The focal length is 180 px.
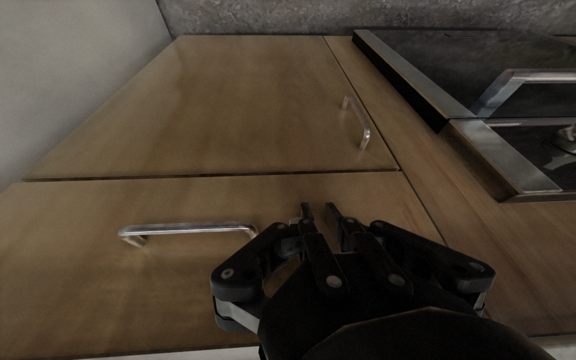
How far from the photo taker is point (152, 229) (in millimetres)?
133

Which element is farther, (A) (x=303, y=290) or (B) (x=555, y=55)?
(B) (x=555, y=55)

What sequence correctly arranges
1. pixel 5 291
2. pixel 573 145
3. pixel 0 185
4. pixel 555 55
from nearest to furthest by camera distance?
pixel 5 291
pixel 573 145
pixel 0 185
pixel 555 55

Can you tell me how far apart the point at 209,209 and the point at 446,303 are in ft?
0.594

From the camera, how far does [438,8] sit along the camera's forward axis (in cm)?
61.9

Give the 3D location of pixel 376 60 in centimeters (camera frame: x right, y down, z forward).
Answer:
(21.0, -28.3, 41.9)

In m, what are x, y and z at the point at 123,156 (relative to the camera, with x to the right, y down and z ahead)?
(-0.213, -0.031, 0.228)

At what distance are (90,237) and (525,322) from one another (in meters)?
0.362

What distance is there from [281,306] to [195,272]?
111 millimetres

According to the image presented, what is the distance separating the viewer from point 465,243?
0.167 m

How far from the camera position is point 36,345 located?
11.7cm

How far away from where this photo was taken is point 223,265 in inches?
3.31

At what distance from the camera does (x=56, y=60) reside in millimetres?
301

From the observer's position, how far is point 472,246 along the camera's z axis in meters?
0.165

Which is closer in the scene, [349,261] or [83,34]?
[349,261]

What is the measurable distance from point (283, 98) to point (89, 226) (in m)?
0.308

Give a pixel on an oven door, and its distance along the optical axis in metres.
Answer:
(514, 69), 0.236 metres

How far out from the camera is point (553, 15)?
2.127ft
